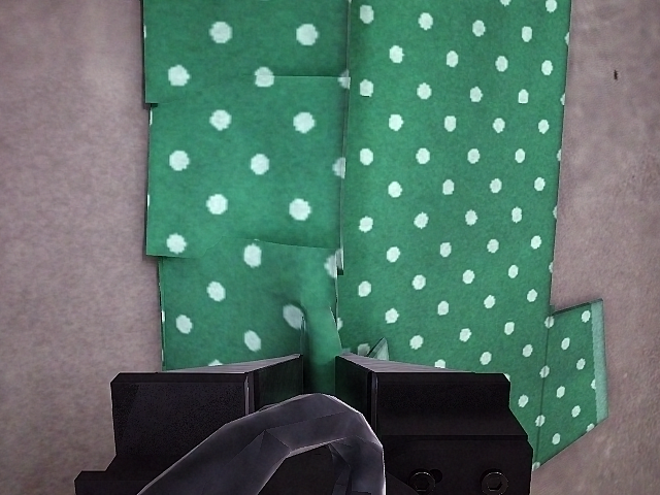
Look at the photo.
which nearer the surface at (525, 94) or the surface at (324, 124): the surface at (324, 124)
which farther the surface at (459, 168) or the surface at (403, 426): the surface at (459, 168)
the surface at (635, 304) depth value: 39.2cm
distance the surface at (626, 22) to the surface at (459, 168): 16.7cm
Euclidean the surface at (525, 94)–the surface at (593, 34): 7.3cm
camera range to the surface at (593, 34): 32.9cm
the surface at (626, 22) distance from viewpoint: 34.0cm
